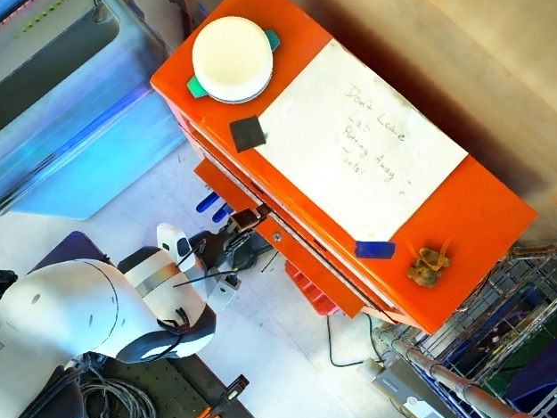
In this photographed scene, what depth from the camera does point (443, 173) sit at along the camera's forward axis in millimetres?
999

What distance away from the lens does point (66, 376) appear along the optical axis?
0.61 meters

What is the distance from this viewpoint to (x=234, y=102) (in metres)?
1.00

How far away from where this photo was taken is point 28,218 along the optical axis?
1.99 metres

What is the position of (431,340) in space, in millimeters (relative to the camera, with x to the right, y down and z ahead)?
(417, 359, 1751)

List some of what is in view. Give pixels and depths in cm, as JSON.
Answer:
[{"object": "round tub", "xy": [237, 56], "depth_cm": 96.1}, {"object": "white rectangular sheet", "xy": [342, 102], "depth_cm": 101.5}]

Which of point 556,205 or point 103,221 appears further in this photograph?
point 103,221

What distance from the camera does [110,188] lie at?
185.1 cm

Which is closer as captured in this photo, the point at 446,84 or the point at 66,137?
the point at 446,84

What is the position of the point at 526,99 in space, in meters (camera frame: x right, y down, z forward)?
(0.343, -0.152, 0.898)

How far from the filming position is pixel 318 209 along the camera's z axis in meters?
1.00

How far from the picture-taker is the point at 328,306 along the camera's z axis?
1768mm

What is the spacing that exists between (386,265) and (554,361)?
0.871 ft

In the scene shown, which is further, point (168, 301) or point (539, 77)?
point (168, 301)

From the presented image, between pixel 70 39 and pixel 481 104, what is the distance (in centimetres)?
95.1

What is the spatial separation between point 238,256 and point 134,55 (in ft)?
2.90

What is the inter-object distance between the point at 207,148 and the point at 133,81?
204 millimetres

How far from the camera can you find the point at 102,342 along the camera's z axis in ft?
2.43
